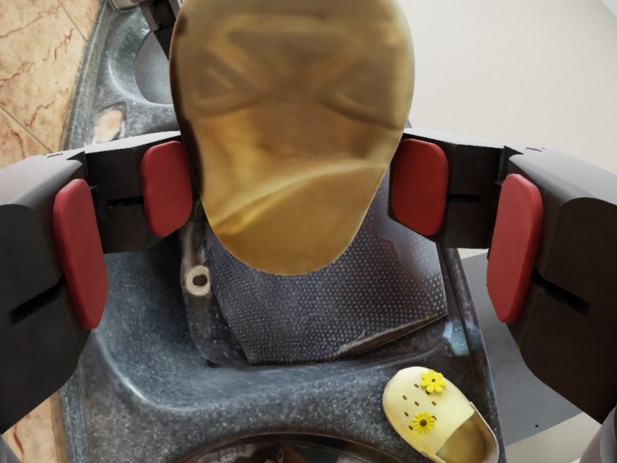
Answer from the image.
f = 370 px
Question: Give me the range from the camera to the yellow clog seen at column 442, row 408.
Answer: around 0.349 m

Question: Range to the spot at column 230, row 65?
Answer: around 0.110 m

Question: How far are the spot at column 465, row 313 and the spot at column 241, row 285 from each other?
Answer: around 0.353 m

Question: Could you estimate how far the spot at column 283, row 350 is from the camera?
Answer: around 0.506 m

